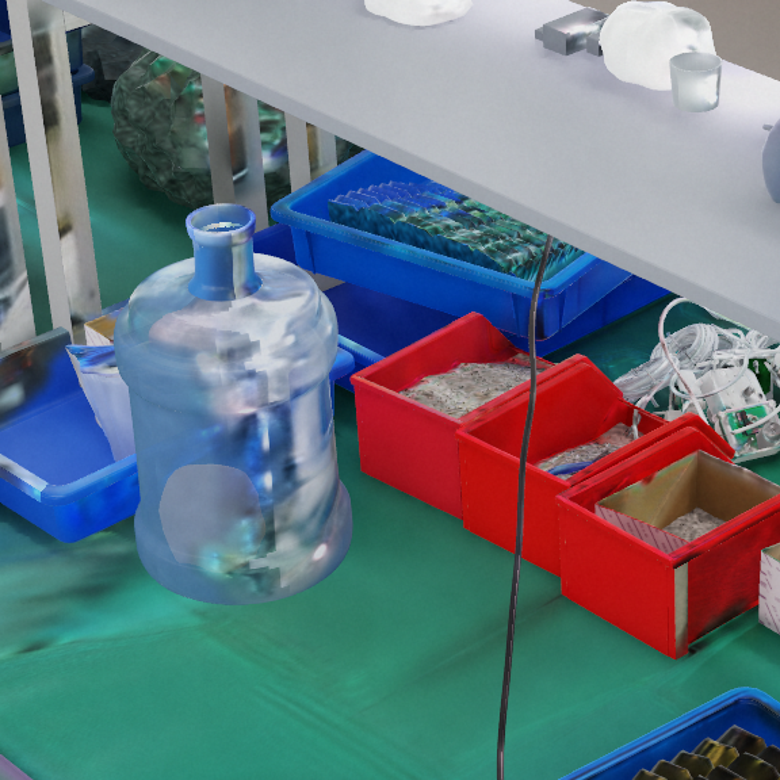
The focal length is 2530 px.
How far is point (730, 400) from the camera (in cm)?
267.8
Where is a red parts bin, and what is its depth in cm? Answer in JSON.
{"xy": [610, 580], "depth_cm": 237.7}
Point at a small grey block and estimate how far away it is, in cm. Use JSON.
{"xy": [572, 31], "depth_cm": 236.9}
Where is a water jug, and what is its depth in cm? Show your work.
Pixel: (229, 438)
Edges: (210, 204), (255, 603)
Apparent size = √((255 - 210)² + (603 - 204)²) = 402 px
Physical size ≈ 38.2 cm
Distance from the camera = focal length · physical size / apparent size = 2530 · 38.2 / 402 = 240.4 cm
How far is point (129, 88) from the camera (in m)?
3.212
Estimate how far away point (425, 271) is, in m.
2.763
